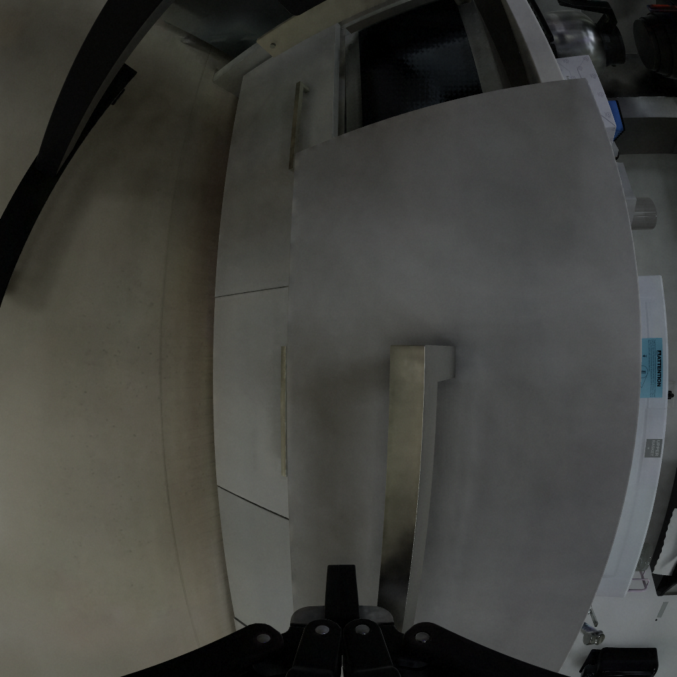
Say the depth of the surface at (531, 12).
0.325 metres
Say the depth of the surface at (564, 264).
0.101 metres
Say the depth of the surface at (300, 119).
0.608 metres
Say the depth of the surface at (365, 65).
0.537 metres
